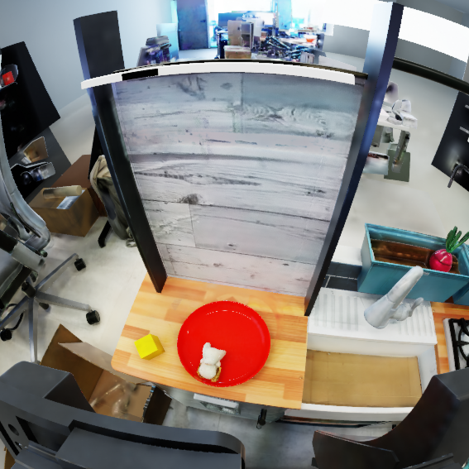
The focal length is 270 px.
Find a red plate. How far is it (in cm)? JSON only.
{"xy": [249, 342], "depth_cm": 52.7}
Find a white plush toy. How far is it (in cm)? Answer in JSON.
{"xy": [212, 360], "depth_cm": 46.4}
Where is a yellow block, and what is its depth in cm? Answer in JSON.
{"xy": [147, 349], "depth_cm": 48.8}
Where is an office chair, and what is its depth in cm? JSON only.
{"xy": [2, 265], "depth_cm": 71.8}
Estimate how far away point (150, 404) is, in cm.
64.6
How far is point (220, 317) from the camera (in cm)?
56.0
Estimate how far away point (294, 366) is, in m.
0.498
